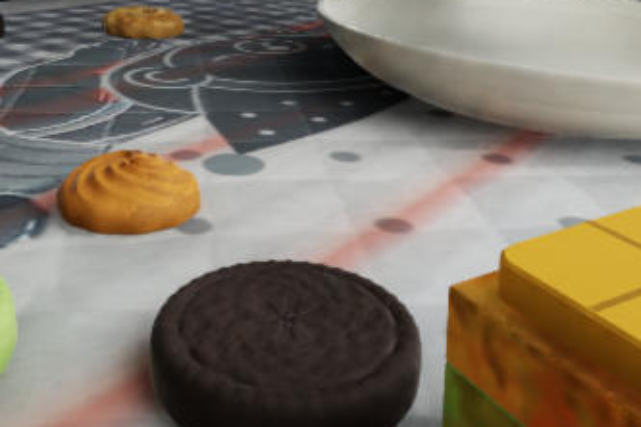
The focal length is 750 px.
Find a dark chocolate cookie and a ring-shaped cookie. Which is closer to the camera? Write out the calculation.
Dark chocolate cookie: pixel (360, 362), depth ≈ 10.8 cm
Ring-shaped cookie: pixel (160, 24), depth ≈ 35.6 cm
Compare the depths: 10.8 < 35.6
Closer: dark chocolate cookie
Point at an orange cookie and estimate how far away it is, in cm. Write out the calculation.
Location: (118, 206)
Opposite edges: (56, 193), (199, 193)
Size in the image = 199 - 56 = 143 px
True size ≈ 3.2 cm
Distance = focal length × true size / size in the image = 750 × 3.2 / 143 = 16.8 cm
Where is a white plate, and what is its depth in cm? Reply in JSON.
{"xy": [437, 35], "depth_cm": 35.9}
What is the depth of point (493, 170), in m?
0.216
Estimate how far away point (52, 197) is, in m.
0.181
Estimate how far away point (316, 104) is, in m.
0.268
